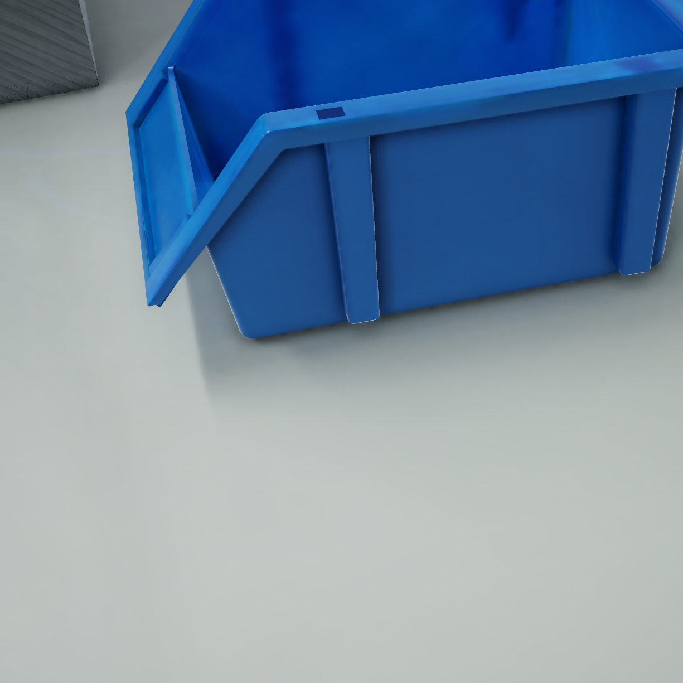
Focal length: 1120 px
Measure how far the spot at pixel (202, 136) and the spot at pixel (335, 160) are from each other. [m]
=> About 0.123 m, straight-line.
What depth does the camera see the spot at pixel (575, 642) at in m?
=> It's 0.265 m away.
How far back from the lens is the spot at pixel (335, 160) in m?
=> Roughly 0.308 m.
Along the optical axis, what's the offset from the spot at pixel (390, 461) to the spot at pixel (202, 136) in m?
=> It's 0.104 m deeper.
Depth reading at the spot at pixel (74, 429) in m?
=> I'd say 0.332 m.
Which is more close to camera, the spot at pixel (632, 596) or the spot at pixel (190, 427)?
=> The spot at pixel (632, 596).
